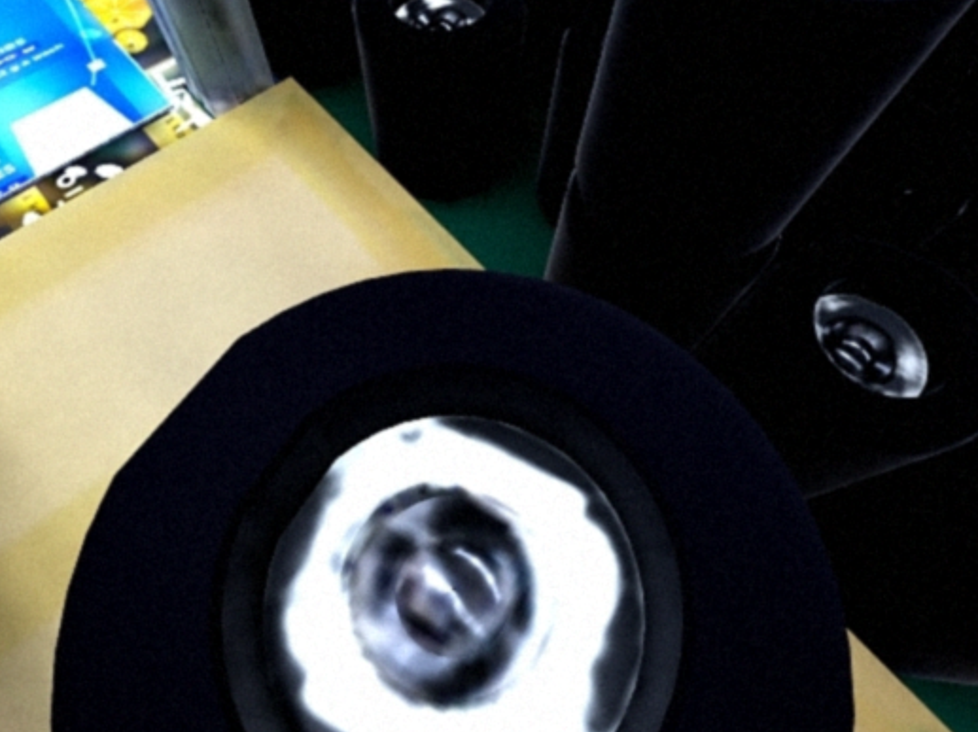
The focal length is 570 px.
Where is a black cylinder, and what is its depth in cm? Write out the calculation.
Pixel: (441, 106)
Edge pixels: (365, 86), (522, 60)
Apparent span = √((522 − 365)² + (86 − 60)²) = 159 px
True span ≈ 8.5 cm
Distance = focal length × true span / apparent span = 570 × 8.5 / 159 = 30.5 cm
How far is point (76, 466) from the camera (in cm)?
26.3
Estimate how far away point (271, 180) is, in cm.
33.4
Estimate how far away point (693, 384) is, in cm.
7.4
